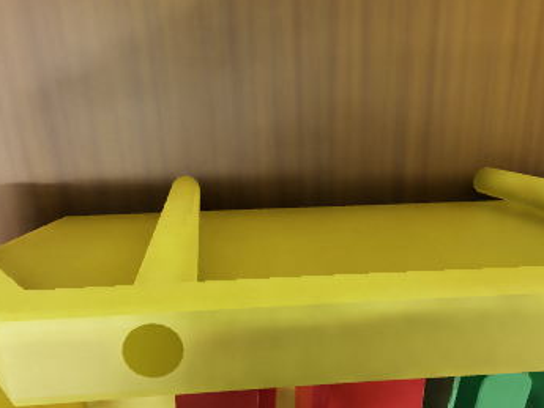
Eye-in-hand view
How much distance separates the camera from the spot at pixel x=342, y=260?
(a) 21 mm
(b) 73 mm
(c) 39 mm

(b) 73 mm

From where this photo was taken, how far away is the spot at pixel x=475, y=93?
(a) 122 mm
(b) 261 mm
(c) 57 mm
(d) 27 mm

(a) 122 mm

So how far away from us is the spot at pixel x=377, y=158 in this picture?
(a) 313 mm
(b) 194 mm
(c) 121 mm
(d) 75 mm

(c) 121 mm

